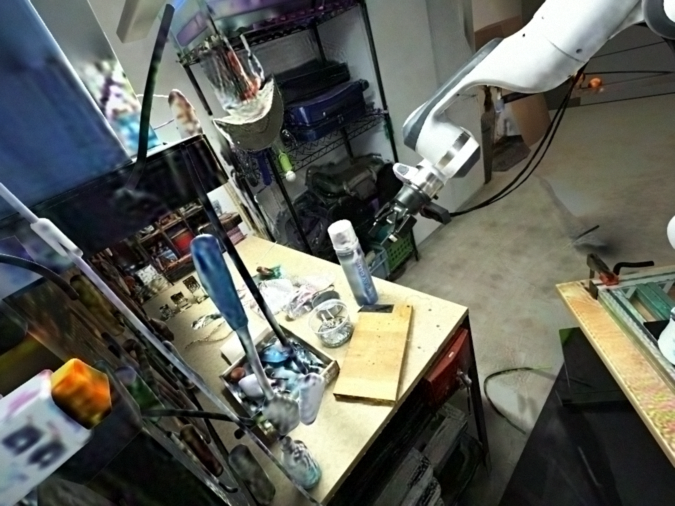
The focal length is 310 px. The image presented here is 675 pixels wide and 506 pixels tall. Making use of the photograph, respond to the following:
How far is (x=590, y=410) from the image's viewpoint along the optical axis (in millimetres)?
1263

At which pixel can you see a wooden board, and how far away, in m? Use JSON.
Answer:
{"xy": [378, 369], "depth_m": 0.668}

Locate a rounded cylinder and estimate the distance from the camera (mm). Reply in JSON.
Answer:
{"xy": [207, 461], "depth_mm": 427}

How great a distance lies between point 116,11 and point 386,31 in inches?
54.55

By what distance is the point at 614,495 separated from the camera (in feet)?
3.424

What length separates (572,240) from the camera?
204.8 cm

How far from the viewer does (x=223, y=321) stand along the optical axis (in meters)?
1.053

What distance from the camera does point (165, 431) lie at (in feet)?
1.282

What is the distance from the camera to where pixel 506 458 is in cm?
123.2

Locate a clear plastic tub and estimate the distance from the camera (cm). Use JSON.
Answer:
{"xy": [335, 335], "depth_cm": 76.7}

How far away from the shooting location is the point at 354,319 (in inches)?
33.50

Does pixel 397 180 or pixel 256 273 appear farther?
pixel 397 180

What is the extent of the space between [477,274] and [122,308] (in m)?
2.207

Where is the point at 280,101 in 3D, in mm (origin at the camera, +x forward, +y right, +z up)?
(1377, -256, 683)

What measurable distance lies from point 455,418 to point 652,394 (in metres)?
0.567

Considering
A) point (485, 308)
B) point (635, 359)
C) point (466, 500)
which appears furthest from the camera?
point (485, 308)

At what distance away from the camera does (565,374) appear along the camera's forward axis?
1.408m

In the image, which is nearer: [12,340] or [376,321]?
[12,340]

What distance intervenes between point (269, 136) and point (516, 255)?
182.7cm

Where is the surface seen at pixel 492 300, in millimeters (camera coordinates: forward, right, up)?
(1907, 962, -293)
